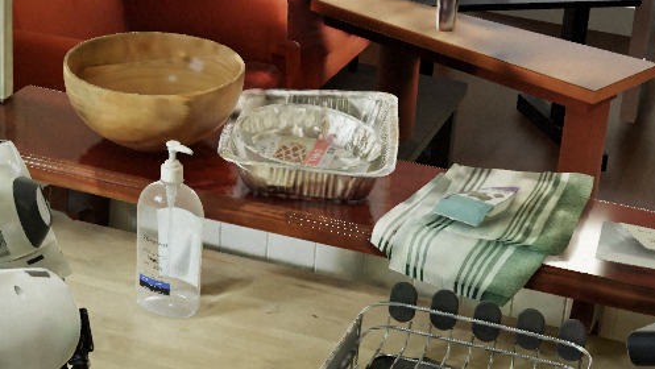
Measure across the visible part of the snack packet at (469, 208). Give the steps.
Real size ≈ 10.7 cm
Opposite edges: (437, 213), (509, 202)
Apparent size = √((509 − 437)² + (213 − 202)²) = 73 px
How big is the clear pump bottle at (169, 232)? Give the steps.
Real size ≈ 20.6 cm
Opposite edges: (168, 317), (171, 181)
Apparent size = √((171 − 168)² + (317 − 181)²) = 136 px
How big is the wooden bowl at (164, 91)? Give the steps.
Real size ≈ 26.3 cm
Opposite edges: (67, 91), (241, 91)
Apparent size = 241 − 67 = 174 px
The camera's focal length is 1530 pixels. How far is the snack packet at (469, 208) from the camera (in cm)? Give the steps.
Depth = focal length × real size ÷ apparent size = 1530 × 10.7 ÷ 73 = 224.3 cm
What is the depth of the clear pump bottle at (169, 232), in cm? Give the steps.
Depth = focal length × real size ÷ apparent size = 1530 × 20.6 ÷ 136 = 231.8 cm
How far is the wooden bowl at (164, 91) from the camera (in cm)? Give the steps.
Depth = focal length × real size ÷ apparent size = 1530 × 26.3 ÷ 174 = 231.3 cm
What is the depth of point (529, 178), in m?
2.403
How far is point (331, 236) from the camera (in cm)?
224.0
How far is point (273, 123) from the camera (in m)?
2.447
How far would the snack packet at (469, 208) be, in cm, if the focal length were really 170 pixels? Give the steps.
Depth = focal length × real size ÷ apparent size = 170 × 10.7 ÷ 73 = 24.9 cm
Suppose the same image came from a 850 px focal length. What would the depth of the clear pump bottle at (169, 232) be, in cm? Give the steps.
Depth = focal length × real size ÷ apparent size = 850 × 20.6 ÷ 136 = 128.8 cm
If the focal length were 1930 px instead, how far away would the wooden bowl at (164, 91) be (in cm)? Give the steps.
Depth = focal length × real size ÷ apparent size = 1930 × 26.3 ÷ 174 = 291.7 cm
